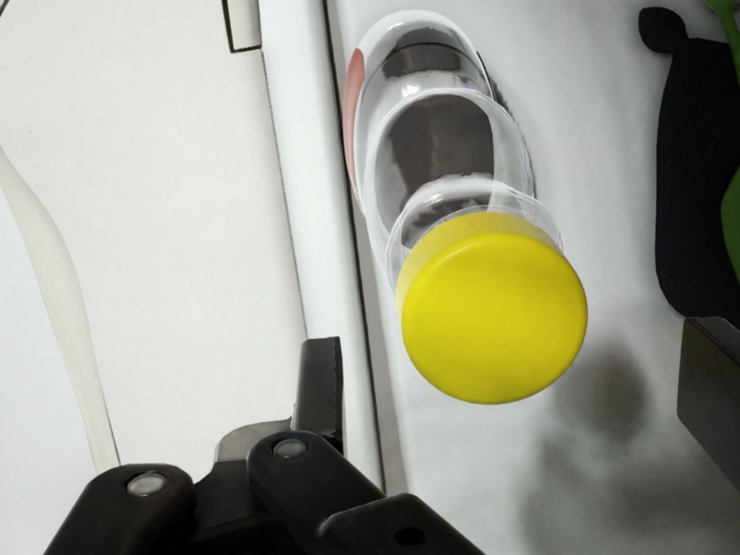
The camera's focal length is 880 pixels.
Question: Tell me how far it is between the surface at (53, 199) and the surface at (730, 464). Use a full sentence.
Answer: In the real scene, the surface at (53, 199) and the surface at (730, 464) are separated by 33.1 cm, point to point.

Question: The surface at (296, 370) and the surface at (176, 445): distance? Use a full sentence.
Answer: The surface at (296, 370) and the surface at (176, 445) sit about 7.4 cm from each other.

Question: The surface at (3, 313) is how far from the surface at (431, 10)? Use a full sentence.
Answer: Going straight from the surface at (431, 10) to the surface at (3, 313) covers 25.4 cm.

